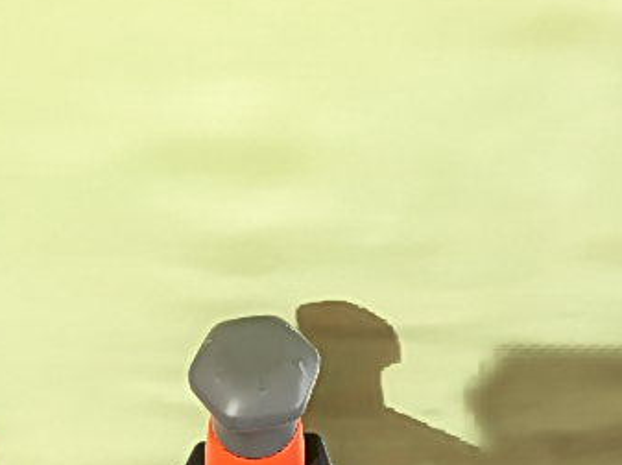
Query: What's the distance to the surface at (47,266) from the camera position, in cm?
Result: 12
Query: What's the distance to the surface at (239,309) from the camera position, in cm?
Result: 12
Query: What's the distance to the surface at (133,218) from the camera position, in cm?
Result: 11
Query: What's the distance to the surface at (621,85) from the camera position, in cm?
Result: 10
